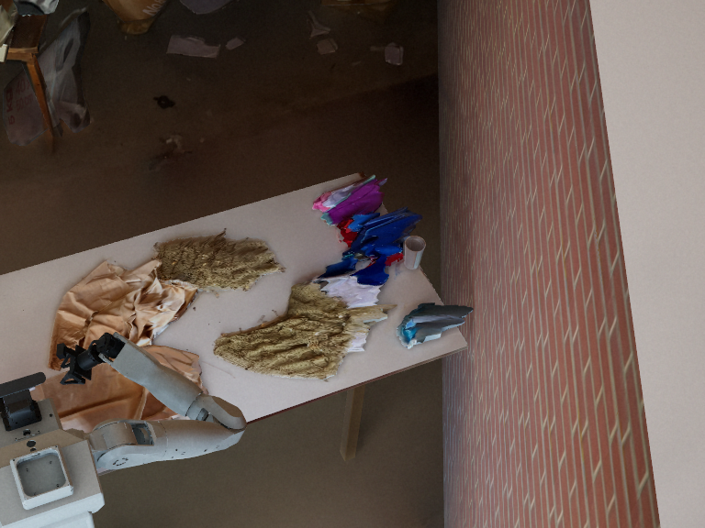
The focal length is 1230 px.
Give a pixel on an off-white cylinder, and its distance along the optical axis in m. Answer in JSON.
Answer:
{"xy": [413, 263], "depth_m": 4.523}

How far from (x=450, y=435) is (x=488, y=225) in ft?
3.425

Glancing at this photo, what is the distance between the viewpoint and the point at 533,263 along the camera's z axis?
3.314 meters

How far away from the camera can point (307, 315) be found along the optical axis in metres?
4.343

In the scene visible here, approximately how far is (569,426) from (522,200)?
0.996m

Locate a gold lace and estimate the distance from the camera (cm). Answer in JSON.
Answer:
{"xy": [301, 332], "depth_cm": 430.2}

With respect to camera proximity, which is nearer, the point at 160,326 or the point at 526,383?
the point at 526,383

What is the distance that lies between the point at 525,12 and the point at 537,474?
1.475 m

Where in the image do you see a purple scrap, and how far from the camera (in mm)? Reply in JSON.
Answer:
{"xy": [362, 203], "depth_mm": 4726}

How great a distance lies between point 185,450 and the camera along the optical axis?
3517mm

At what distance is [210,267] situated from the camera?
4440 millimetres

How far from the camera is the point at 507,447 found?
11.565 ft

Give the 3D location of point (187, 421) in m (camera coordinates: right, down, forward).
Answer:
(-0.477, 0.456, 3.561)

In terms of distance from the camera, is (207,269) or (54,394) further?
(207,269)

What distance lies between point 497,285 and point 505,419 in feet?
1.654

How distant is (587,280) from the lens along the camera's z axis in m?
2.654

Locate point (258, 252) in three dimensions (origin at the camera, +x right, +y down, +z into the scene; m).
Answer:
(-0.347, -0.042, 4.534)

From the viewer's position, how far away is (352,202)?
4720 mm

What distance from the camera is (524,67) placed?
3.702 meters

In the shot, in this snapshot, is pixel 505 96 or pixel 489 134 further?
pixel 489 134
